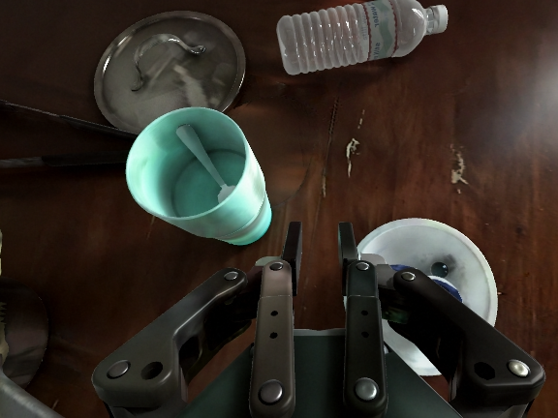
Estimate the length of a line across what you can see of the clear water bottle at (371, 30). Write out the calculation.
Real span ≈ 18.1 cm
Opposite edges: (280, 46), (433, 20)
Span in pixels = √((433 − 280)² + (46 − 20)²) = 155 px
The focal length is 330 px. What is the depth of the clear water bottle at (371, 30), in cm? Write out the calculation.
Distance = focal length × real span / span in pixels = 330 × 18.1 / 155 = 38.5 cm
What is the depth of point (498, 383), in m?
0.09
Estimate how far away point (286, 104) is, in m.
0.40
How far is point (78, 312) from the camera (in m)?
0.34
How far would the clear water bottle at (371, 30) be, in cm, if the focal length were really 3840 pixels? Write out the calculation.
Distance = focal length × real span / span in pixels = 3840 × 18.1 / 155 = 448.4 cm
